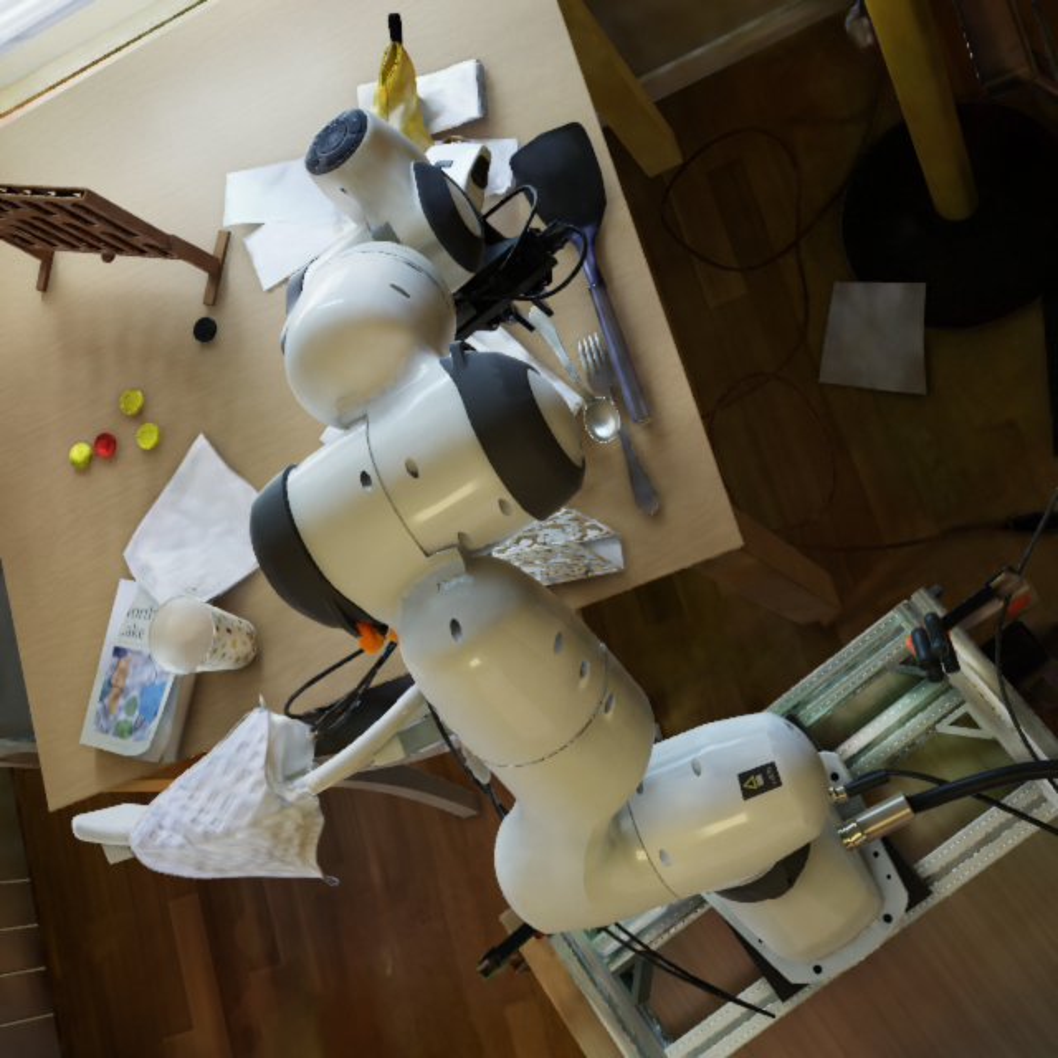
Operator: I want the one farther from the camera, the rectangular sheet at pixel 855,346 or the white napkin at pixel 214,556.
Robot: The rectangular sheet.
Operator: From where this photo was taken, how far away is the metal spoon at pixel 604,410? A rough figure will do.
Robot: Around 1.4 meters.
